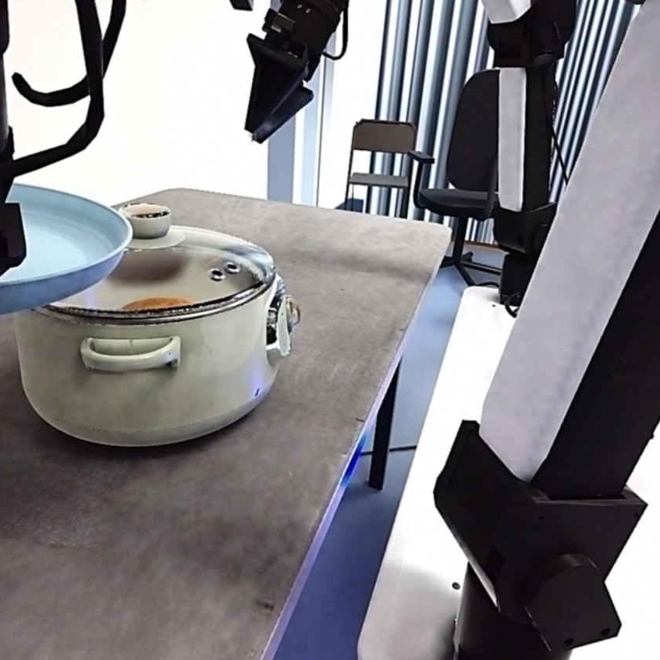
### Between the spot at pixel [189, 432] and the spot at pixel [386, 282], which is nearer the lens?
The spot at pixel [189, 432].

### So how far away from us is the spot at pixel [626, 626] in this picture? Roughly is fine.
Its depth is about 0.35 meters.

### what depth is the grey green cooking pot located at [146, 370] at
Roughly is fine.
That's 0.41 meters.

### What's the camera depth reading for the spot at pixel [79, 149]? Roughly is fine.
The depth is 0.11 meters.

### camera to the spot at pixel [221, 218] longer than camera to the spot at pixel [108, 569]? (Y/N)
Y

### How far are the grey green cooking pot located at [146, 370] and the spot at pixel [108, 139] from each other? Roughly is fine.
About 0.95 meters, straight-line.

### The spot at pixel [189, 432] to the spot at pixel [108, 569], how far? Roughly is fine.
Straight line: 0.12 meters.

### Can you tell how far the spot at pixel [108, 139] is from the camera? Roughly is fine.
Around 1.16 meters.

